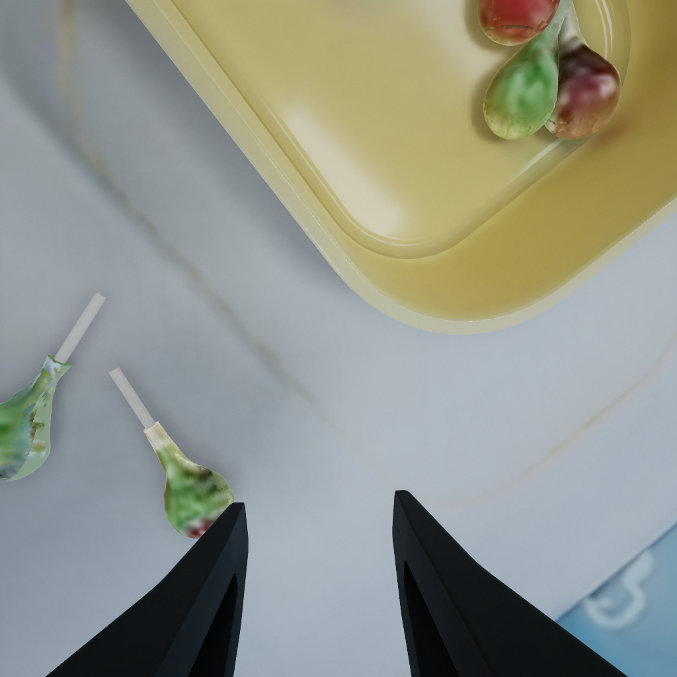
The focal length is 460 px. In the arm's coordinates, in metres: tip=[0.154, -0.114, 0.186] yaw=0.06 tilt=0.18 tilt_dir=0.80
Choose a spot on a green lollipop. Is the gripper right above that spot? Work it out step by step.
Green lollipop: at (524, 92)
Spot straight below the gripper: (289, 372)
Gap right in the picture ≈ 0.083 m
Gap up in the picture ≈ 0.107 m
Picture right, in the arm's axes = (cos(yaw), sin(yaw)) = (cos(0.06), sin(0.06)) = (0.998, 0.060)
Picture up, in the arm's axes = (-sin(yaw), cos(yaw)) = (-0.060, 0.998)
Move = gap right × picture right + gap up × picture up = 0.083 × (0.998, 0.060) + 0.107 × (-0.060, 0.998) = (0.076, 0.112) m
New position = tip + move = (0.154, -0.114) + (0.076, 0.112) = (0.230, -0.002) m
Distance to move = √(0.076² + 0.112²) = 0.135 m
Lined up (within 0.02 m)? 0.135 ≥ 0.02, so no
